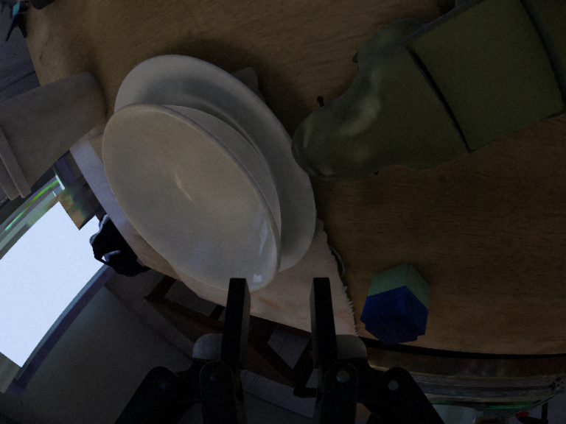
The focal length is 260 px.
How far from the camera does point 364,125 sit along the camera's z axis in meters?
0.061

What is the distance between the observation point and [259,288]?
5.97 inches

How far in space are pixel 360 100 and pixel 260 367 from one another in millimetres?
1845

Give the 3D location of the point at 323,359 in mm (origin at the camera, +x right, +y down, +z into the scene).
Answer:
(15, 54, 81)

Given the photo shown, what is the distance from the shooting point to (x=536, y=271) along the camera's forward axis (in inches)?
4.14

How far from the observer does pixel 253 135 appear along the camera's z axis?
0.120 metres

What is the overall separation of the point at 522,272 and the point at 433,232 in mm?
77

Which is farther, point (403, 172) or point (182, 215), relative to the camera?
point (182, 215)

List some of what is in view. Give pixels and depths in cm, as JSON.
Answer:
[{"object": "white lidded paper cup", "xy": [79, 98], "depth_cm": 15.5}, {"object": "blue toy brick", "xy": [390, 325], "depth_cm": 13.1}, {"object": "white bowl", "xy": [189, 190], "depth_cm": 19.1}]

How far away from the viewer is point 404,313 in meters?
0.128

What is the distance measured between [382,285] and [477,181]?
3.56 inches

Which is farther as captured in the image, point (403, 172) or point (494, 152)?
point (403, 172)

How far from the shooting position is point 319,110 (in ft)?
0.253

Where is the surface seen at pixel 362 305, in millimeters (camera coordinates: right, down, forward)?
(70, 83, 207)

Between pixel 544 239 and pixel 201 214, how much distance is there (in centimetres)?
24.3

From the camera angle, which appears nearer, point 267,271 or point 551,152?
point 551,152

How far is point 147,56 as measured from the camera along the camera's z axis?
13.4 centimetres

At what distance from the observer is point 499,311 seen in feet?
0.457
